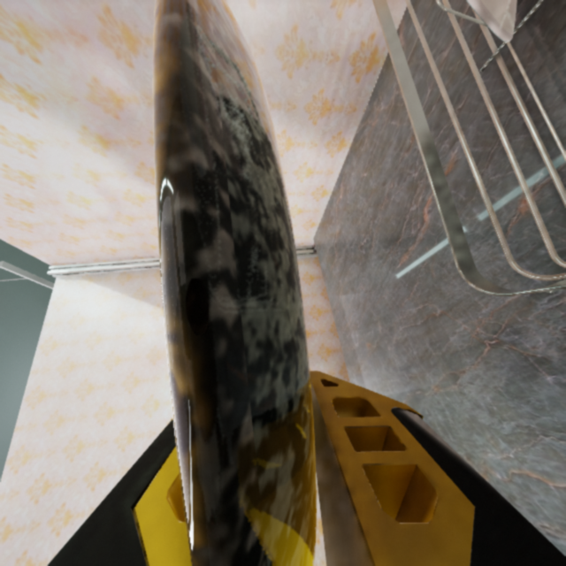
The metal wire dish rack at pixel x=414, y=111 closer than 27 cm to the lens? Yes.
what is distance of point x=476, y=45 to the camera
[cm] 22.4
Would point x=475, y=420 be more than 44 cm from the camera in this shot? No.
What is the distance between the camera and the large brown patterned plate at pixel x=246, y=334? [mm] 20
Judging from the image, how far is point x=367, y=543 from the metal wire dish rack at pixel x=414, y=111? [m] 0.256
